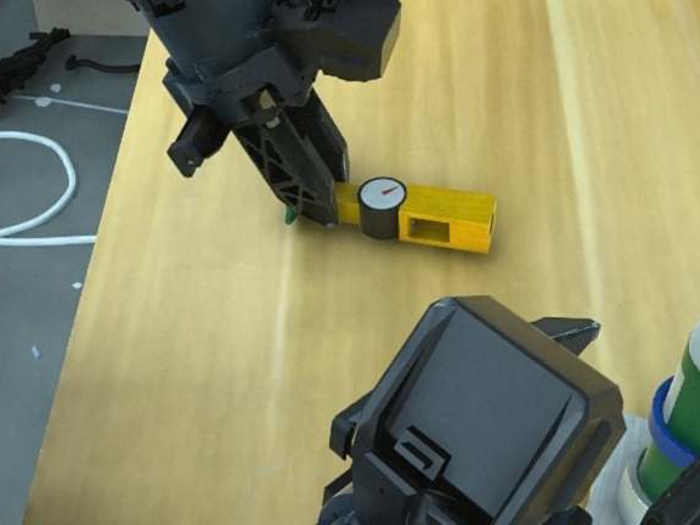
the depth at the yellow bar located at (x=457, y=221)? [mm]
511
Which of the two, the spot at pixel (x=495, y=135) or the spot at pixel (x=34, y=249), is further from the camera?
spot at pixel (x=34, y=249)
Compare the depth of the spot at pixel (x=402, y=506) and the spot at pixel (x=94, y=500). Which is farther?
spot at pixel (x=94, y=500)
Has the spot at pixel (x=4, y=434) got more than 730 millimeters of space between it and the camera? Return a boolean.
true
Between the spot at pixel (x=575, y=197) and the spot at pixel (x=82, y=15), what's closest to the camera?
spot at pixel (x=575, y=197)
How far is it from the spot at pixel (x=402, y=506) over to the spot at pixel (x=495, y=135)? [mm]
399
